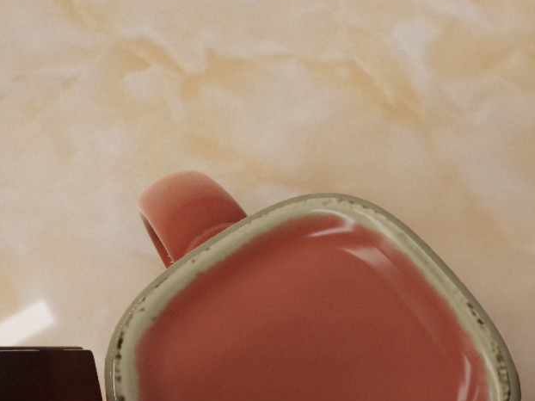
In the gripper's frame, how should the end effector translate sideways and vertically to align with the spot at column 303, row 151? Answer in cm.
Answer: Left: 0.6 centimeters, down: 1.9 centimeters
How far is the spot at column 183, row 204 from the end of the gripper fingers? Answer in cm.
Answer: About 3.5 centimeters
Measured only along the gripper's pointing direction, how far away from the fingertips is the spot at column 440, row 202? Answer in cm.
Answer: About 9.1 centimeters
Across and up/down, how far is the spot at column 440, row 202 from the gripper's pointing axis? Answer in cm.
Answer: Right: 3.1 centimeters, down: 2.6 centimeters
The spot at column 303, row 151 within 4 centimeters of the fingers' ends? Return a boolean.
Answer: False
